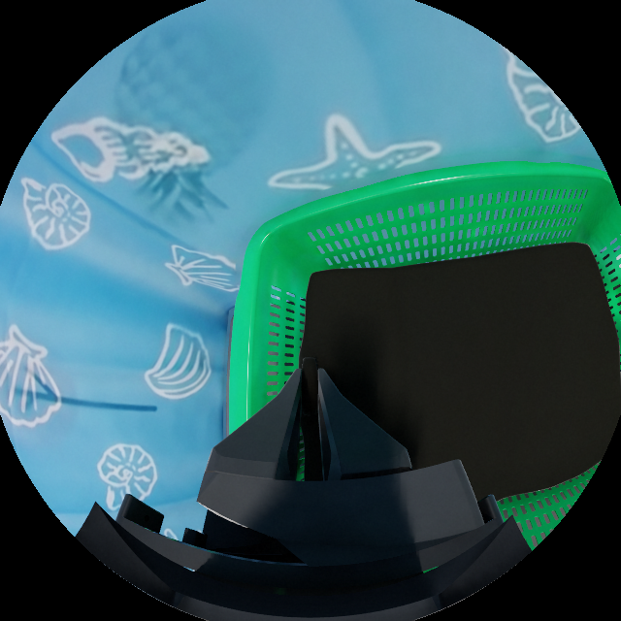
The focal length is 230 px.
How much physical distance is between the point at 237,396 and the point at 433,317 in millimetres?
145

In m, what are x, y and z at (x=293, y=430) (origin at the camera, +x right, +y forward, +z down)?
(-0.008, 0.100, 0.059)

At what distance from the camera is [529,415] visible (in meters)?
0.089

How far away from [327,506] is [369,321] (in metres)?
0.127

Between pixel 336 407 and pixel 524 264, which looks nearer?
pixel 336 407

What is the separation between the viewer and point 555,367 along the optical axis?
8.6 centimetres

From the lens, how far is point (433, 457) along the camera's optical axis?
114 mm

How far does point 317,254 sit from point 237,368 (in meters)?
0.114

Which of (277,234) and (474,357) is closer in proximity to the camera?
(474,357)

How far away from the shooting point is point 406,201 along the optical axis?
130 millimetres

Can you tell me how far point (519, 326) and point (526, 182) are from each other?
0.103 m

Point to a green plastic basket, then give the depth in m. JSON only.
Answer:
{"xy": [285, 258], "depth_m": 0.186}

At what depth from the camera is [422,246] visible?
0.167 metres

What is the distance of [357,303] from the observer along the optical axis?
158 mm

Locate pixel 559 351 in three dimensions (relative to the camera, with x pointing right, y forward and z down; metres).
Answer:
(0.176, 0.087, 0.029)

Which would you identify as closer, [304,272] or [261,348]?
[261,348]

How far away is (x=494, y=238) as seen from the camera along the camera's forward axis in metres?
0.140

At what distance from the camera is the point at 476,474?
95 millimetres
